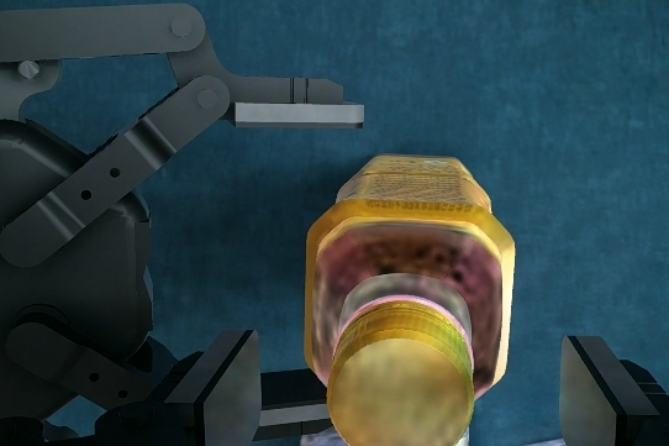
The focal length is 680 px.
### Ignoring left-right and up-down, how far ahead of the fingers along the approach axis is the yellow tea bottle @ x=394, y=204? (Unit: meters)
0.057 m

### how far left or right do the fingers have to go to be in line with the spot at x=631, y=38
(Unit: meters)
right: 0.100 m

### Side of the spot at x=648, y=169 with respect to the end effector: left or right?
right

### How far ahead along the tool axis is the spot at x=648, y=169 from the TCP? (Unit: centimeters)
19.5 cm

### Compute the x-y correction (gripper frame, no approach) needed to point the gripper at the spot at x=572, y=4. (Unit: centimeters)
right: 7.2 cm, then up: 9.8 cm

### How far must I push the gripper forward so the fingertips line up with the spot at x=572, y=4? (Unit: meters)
0.195 m

